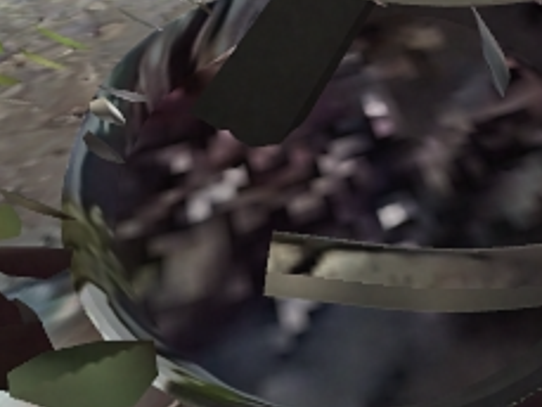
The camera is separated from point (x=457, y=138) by 15.1 in.
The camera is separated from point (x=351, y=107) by 16.6 in.
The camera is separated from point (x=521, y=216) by 13.2 in.
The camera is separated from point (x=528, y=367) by 10.1 in.
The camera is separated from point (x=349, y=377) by 12.0 in.
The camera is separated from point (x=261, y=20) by 17.0 in.
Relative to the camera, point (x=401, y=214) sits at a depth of 13.9 in.
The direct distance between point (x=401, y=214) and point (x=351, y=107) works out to 4.4 in.
